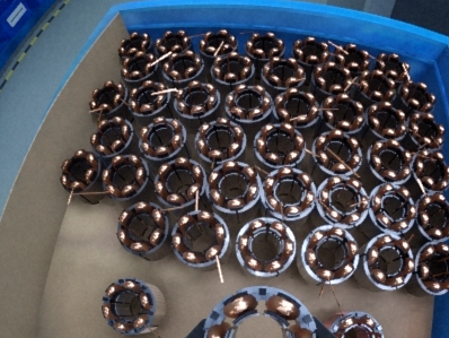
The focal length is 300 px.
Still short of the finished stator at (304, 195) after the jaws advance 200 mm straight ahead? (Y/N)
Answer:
N
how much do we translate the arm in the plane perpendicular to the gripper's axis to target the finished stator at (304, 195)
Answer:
Right: 31 mm and up: 18 mm
